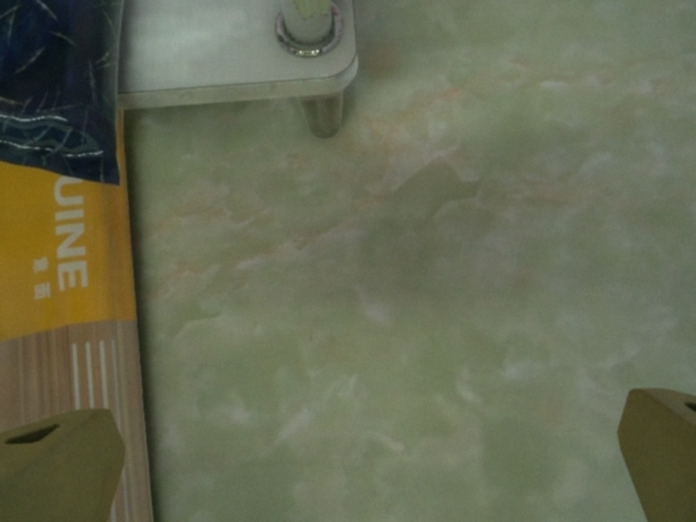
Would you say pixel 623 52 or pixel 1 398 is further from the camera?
pixel 623 52

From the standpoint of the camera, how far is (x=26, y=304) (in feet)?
0.843

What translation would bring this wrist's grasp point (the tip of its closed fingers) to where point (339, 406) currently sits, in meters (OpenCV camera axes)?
(-0.008, 0.044, 0.167)

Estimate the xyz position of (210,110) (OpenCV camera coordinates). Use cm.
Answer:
(-8.2, -9.1, 30.9)

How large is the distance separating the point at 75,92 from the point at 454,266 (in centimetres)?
19.3

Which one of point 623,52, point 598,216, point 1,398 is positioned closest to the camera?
point 1,398

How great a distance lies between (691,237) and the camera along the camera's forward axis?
0.907ft

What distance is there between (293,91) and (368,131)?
83 mm

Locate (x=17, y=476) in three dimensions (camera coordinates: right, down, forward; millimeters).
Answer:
(-45, 29, 70)

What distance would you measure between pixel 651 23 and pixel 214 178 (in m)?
0.277

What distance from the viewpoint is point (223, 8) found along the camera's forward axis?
0.751ft

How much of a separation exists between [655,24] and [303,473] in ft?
1.075

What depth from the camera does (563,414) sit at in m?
0.257

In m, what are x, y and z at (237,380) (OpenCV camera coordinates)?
(-0.057, 0.062, 0.268)

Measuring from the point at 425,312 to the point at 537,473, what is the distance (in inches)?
3.72

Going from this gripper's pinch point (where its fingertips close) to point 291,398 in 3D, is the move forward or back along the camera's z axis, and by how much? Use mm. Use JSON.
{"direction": "forward", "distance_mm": 169}

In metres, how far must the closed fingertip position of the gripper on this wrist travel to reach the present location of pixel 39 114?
0.170

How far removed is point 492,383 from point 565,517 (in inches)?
2.71

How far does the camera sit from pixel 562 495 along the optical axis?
0.812ft

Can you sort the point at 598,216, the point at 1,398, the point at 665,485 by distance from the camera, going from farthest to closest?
the point at 598,216, the point at 1,398, the point at 665,485

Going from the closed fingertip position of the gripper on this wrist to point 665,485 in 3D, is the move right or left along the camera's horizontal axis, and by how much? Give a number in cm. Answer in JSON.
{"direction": "right", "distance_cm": 4.7}

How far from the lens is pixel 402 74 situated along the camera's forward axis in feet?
1.015

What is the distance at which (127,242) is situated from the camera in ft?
0.904

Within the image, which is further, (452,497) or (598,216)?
(598,216)

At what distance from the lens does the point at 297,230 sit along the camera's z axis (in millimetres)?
288

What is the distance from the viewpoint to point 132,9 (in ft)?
0.756

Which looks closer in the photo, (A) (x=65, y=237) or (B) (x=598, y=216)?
(A) (x=65, y=237)
